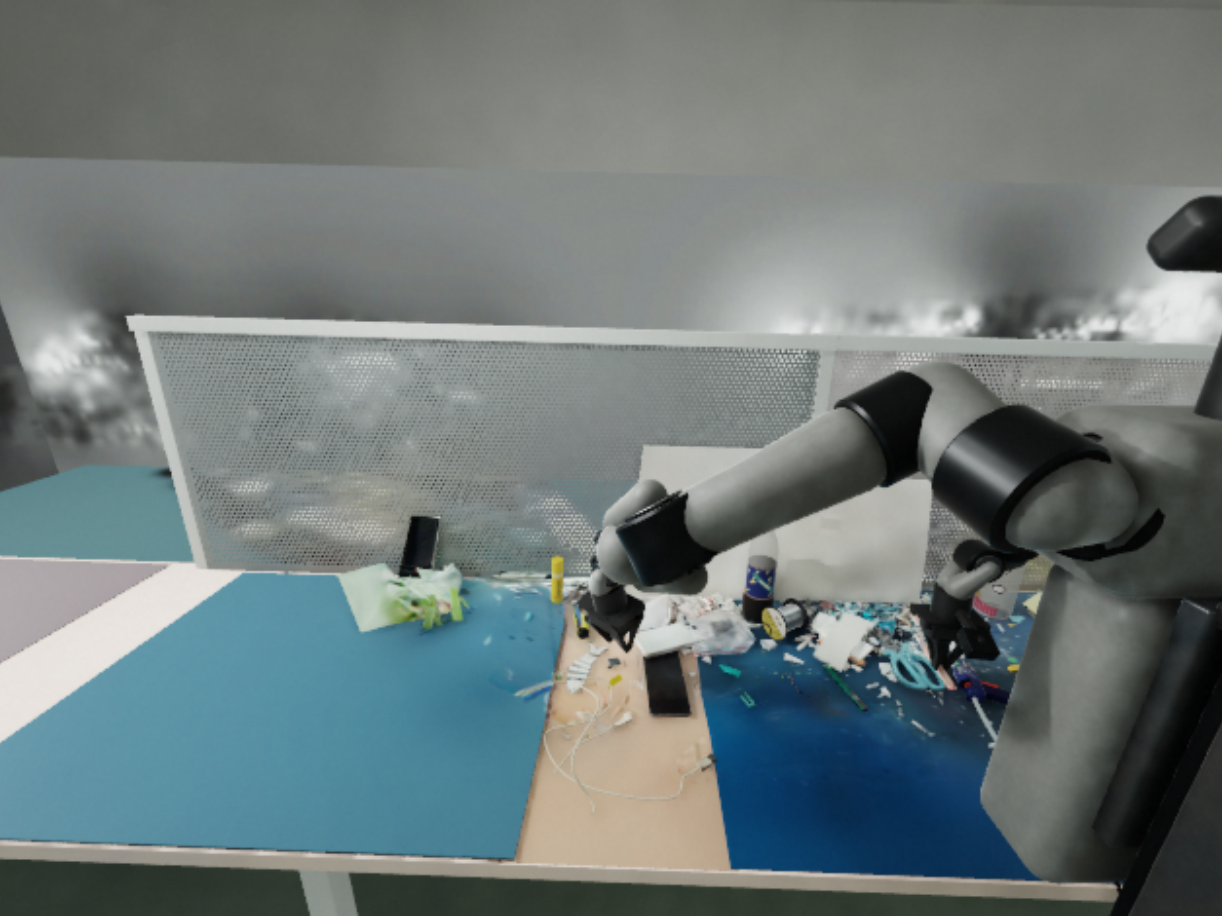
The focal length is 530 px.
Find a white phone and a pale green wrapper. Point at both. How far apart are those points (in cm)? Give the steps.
White phone: pixel (685, 636), depth ≈ 102.8 cm
Pale green wrapper: pixel (382, 597), depth ≈ 110.1 cm
Gap in the image plane ≈ 62.8 cm
Depth gap = 110.1 - 102.8 = 7.3 cm
Distance = √(gap in the image plane² + depth gap²) = √(62.8² + 7.3²) = 63.2 cm
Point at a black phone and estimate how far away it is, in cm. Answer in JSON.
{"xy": [677, 702], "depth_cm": 88.0}
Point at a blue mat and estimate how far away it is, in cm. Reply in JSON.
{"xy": [386, 731], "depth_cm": 81.1}
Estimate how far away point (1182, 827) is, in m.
0.37
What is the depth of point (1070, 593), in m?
0.42
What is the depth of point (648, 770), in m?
0.76
